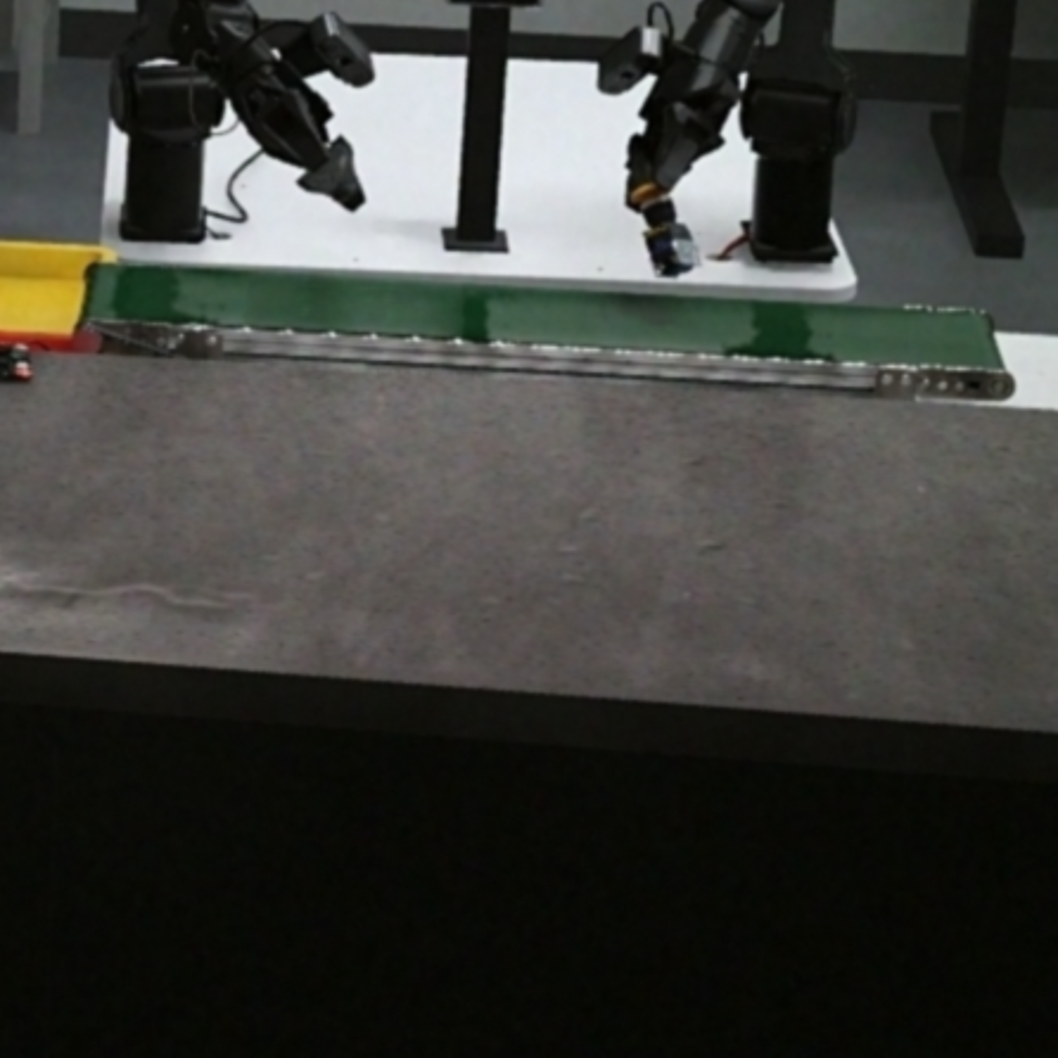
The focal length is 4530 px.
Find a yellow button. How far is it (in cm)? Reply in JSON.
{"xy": [674, 243], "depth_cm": 370.8}
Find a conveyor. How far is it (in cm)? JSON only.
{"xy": [627, 361], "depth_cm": 366.5}
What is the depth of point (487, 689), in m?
2.947
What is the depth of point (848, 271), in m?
4.105
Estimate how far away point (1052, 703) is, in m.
2.960
